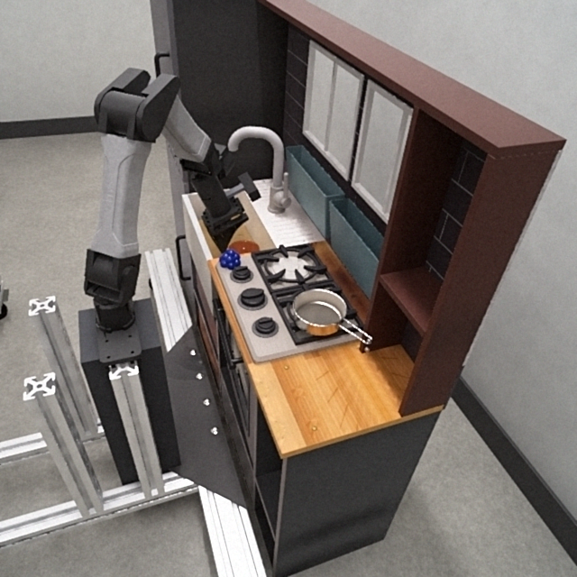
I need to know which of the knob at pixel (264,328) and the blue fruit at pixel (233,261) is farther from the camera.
The blue fruit.

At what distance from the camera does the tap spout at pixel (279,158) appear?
46.0 inches.

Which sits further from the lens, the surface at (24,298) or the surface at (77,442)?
The surface at (24,298).

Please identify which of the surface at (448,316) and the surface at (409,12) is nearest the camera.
The surface at (448,316).

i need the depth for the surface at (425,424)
33.4 inches.

